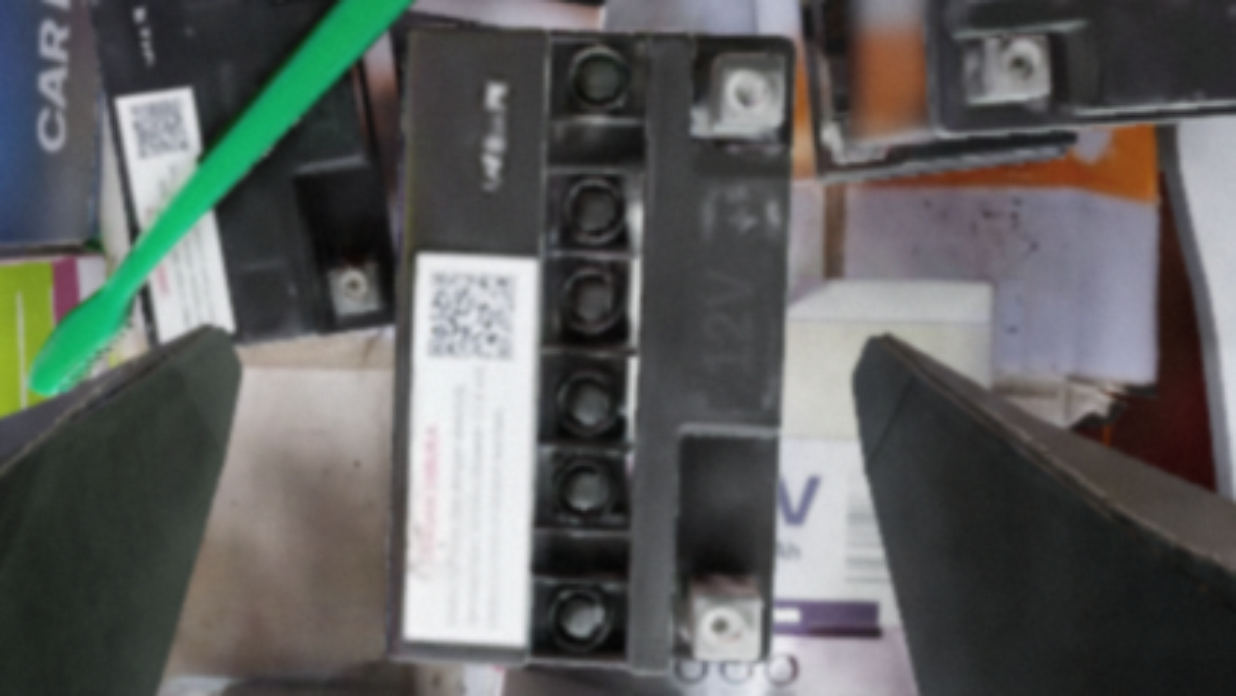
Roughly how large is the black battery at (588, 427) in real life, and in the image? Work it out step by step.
Physical span ≈ 11.1 cm
Opposite edges: (581, 666), (600, 29)
Apparent span = √((600 - 581)² + (666 - 29)²) = 637 px
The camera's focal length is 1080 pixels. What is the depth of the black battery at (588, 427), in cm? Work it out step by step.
Distance = focal length × physical span / apparent span = 1080 × 11.1 / 637 = 18.8 cm
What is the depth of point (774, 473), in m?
0.195
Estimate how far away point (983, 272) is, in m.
0.375
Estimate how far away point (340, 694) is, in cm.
38.1
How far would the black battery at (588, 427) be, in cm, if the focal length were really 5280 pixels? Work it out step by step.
Distance = focal length × physical span / apparent span = 5280 × 11.1 / 637 = 92.0 cm
